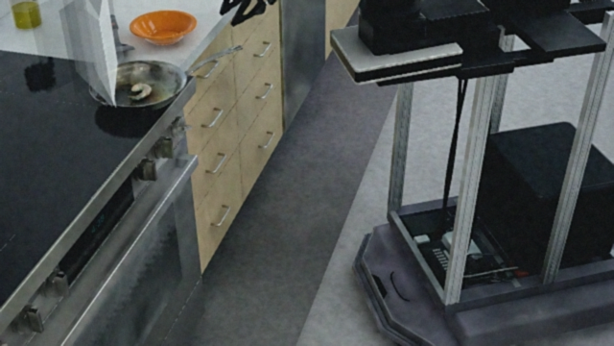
The shrimp at (145,92) has a depth from the camera of 185 cm.
The drawer at (200,183) has a depth from the camera of 233 cm.
The orange bowl at (149,24) has a depth from the camera of 214 cm.
The frying pan at (165,90) has a depth from the camera of 188 cm.
Pixel (1,173) has a depth from the camera of 162 cm.
Pixel (601,318) has a depth from the camera of 233 cm.
The distance between the lens and pixel (110,117) is 179 cm.
